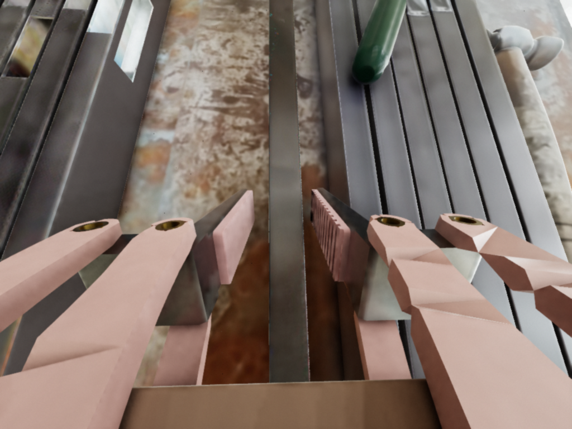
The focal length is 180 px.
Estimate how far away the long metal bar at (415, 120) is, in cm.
11.8
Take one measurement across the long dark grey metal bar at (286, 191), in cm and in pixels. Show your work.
Real span ~ 1.8 cm
Opposite edges: (268, 191), (301, 191)
Apparent span = 301 - 268 = 33 px
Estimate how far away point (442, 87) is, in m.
0.124
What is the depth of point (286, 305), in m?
0.087
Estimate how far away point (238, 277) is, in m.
0.127
